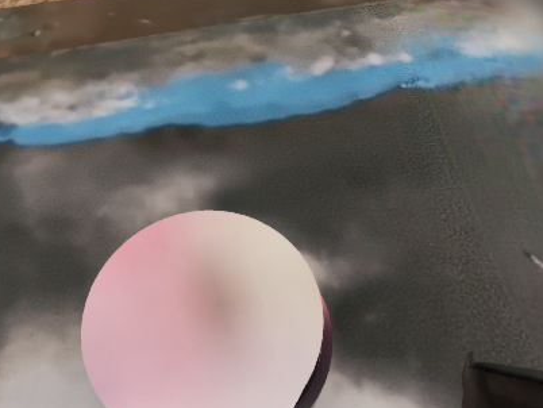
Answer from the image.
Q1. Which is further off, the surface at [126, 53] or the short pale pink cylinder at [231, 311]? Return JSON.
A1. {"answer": "surface at [126, 53]"}

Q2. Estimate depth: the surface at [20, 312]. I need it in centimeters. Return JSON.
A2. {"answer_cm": 17.3}

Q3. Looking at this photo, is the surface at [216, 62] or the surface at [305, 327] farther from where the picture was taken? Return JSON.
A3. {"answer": "surface at [216, 62]"}

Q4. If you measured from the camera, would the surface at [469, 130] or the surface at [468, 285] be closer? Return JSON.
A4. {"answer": "surface at [468, 285]"}

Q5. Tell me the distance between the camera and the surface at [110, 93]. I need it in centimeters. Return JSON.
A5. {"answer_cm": 23.6}

